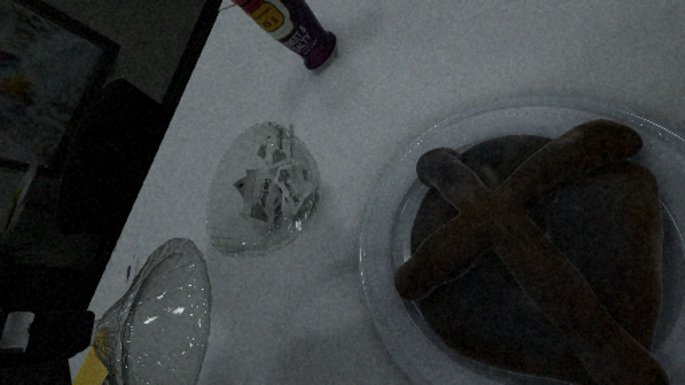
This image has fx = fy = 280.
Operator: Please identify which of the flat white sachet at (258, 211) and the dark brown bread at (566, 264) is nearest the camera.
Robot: The dark brown bread
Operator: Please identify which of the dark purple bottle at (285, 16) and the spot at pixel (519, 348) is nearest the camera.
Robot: The spot at pixel (519, 348)
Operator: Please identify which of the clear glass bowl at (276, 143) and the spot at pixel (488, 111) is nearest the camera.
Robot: The spot at pixel (488, 111)
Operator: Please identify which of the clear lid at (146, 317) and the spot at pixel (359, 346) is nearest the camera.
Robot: The clear lid at (146, 317)
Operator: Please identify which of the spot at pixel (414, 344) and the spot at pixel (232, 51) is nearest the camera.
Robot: The spot at pixel (414, 344)
